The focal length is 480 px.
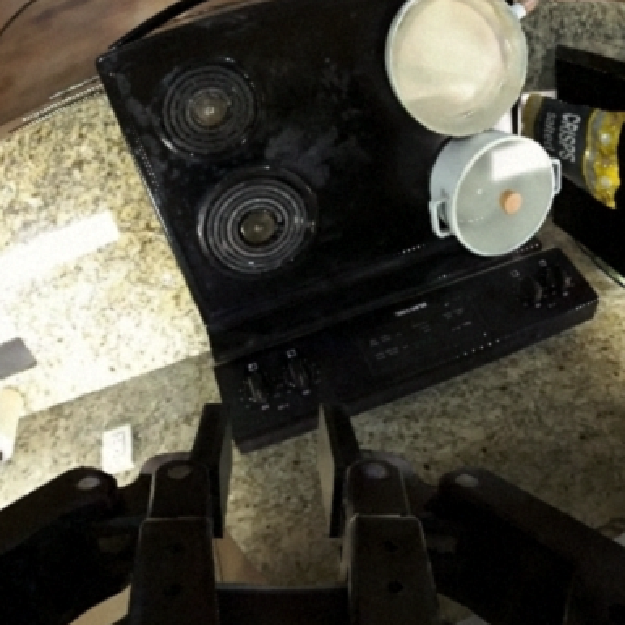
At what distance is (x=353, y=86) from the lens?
2.542 ft

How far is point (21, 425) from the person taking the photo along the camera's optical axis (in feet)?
3.279

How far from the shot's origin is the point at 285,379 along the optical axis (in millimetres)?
812

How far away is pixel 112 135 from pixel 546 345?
0.915 metres

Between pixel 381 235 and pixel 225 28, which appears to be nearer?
pixel 225 28

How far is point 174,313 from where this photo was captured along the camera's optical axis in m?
0.996

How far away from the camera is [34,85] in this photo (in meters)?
1.294

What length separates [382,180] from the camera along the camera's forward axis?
2.943 ft

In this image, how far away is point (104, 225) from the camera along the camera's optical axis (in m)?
0.839

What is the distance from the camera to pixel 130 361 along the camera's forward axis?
1032 mm

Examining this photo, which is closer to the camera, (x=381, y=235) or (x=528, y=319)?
(x=528, y=319)

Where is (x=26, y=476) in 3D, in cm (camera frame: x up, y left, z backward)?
(-35.3, 61.7, -87.0)

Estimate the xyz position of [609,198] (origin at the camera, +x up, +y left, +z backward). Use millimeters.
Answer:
(237, -603, -832)

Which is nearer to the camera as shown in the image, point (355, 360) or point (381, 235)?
point (355, 360)

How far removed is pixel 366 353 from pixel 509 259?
0.414m

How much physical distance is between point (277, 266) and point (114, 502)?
2.799ft

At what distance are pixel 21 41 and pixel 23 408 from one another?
3.853 feet
